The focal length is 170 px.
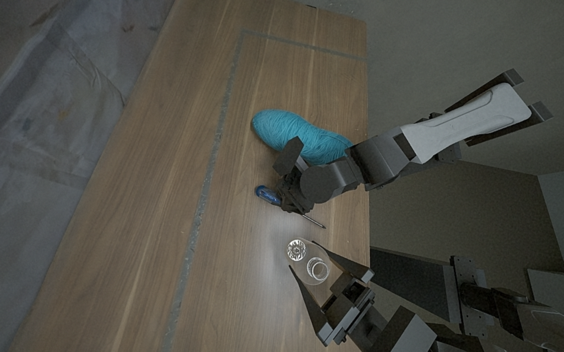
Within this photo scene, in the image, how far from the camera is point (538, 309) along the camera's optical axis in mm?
332

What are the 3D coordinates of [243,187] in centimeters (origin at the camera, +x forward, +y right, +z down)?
(46.4, -10.5, 3.1)

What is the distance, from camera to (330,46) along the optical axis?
2.144 ft

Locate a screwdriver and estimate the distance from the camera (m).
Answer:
[274, 196], 0.436 m

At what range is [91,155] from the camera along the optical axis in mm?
410

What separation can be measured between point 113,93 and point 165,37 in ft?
0.89

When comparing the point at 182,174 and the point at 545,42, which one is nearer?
the point at 182,174

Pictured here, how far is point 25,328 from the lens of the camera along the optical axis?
331mm

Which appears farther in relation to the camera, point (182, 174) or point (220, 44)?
point (220, 44)

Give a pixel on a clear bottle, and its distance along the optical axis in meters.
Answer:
(303, 252), 0.274 meters

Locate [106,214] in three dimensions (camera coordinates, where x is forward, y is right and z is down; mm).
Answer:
(401, -417, 91)

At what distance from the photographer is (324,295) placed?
1.389 ft

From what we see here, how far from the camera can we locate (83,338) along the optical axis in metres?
0.34

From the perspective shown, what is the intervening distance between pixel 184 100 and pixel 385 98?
1.17m

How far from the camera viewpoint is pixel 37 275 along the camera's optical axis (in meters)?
0.34

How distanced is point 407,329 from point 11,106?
2.022ft

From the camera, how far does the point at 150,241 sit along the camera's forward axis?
400 millimetres

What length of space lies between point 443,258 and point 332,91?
175.1cm

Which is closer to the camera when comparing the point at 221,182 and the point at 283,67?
the point at 221,182
